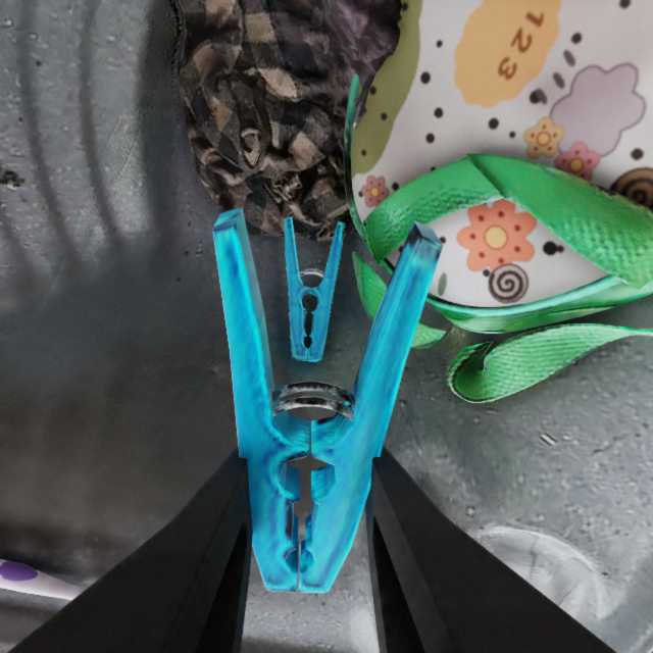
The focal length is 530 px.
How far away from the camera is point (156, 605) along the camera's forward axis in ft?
0.189

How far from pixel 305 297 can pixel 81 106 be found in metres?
0.164

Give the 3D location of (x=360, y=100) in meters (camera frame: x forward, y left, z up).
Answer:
(0.261, -0.017, 0.112)

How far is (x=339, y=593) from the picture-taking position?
26.3cm

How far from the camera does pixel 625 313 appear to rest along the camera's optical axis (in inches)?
8.55

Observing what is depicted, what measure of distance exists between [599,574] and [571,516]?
0.039m

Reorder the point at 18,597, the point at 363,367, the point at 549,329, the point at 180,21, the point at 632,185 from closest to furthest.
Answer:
the point at 363,367 → the point at 632,185 → the point at 549,329 → the point at 18,597 → the point at 180,21

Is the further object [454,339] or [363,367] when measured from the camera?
[454,339]

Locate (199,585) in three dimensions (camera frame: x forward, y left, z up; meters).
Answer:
(0.065, 0.016, -0.032)

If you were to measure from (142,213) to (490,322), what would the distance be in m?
0.216

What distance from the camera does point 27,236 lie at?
0.283 metres

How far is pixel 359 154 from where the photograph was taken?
10.86 inches

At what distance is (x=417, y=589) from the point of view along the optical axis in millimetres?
66

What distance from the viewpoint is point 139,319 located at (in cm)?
30.9

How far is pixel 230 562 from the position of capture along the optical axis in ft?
0.318

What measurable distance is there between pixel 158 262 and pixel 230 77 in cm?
11.9

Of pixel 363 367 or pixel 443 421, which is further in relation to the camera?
pixel 443 421
